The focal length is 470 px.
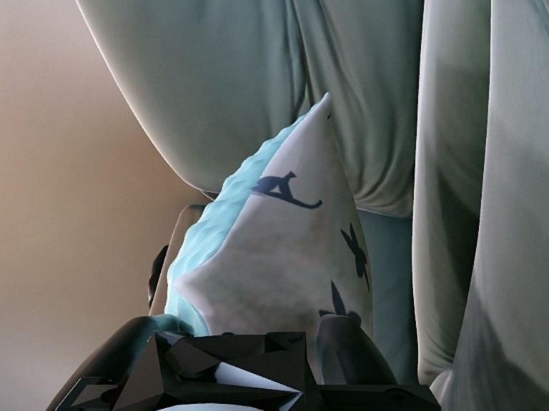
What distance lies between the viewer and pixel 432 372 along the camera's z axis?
56.2 cm

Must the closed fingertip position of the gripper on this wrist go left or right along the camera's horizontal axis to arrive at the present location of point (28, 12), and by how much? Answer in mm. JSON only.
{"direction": "left", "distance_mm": 530}

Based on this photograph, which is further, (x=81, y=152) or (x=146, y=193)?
(x=146, y=193)

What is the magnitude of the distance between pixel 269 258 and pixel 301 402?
111 millimetres

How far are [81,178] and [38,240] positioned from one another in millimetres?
376

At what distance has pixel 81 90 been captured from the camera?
46.45 inches

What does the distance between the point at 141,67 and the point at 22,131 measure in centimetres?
74.0

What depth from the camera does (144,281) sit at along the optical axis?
1.773 metres

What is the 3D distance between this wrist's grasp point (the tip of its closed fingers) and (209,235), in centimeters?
4.0

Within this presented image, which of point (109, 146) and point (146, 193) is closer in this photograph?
point (109, 146)

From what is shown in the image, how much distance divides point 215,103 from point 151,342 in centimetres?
63.6

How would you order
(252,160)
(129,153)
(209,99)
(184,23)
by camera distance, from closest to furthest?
(252,160)
(184,23)
(209,99)
(129,153)

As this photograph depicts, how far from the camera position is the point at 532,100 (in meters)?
0.144

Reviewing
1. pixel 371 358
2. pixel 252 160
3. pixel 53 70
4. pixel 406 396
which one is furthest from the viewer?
pixel 53 70

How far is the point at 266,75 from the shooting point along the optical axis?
64.7 centimetres

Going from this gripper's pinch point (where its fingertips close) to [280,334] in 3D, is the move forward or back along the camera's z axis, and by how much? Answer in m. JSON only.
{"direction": "back", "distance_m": 0.082}

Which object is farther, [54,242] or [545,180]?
[54,242]

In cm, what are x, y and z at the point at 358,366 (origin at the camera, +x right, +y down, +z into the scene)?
(2.2, 4.2, 12.4)

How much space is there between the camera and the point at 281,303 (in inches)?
7.10

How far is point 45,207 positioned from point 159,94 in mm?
951

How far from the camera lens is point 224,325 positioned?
0.151 metres

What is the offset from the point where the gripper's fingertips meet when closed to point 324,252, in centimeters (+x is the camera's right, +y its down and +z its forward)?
(3.5, -2.4, 5.0)

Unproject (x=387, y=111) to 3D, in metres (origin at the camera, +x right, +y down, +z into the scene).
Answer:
(0.143, -0.119, 0.600)

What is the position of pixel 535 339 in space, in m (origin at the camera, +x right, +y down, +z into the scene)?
(0.085, 0.044, 0.154)

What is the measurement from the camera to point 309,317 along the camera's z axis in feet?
0.642

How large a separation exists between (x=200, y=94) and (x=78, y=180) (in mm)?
852

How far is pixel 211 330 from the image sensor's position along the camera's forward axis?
0.489 feet
